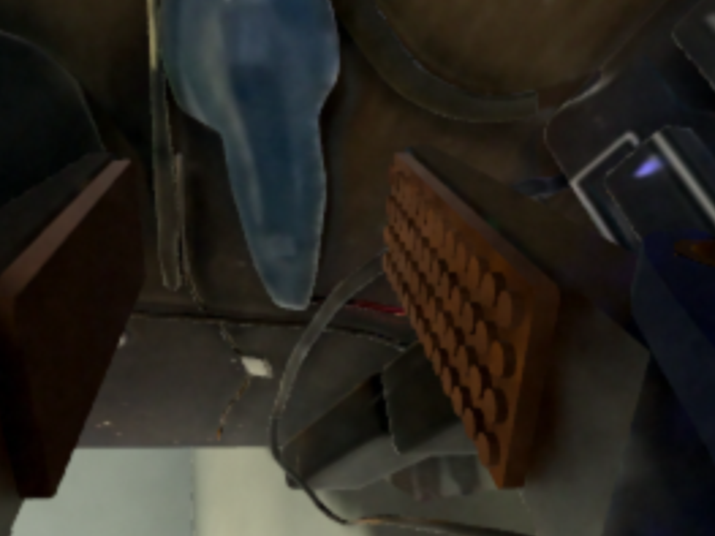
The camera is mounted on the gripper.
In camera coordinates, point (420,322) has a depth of 8.1 centimeters.
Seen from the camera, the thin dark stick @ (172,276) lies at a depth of 16.3 centimeters.
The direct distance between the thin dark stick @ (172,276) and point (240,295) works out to 3.0 centimeters.
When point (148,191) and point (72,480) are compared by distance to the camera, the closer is point (148,191).
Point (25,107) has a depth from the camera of 8.8 centimeters.
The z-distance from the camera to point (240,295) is 18.9 centimeters.
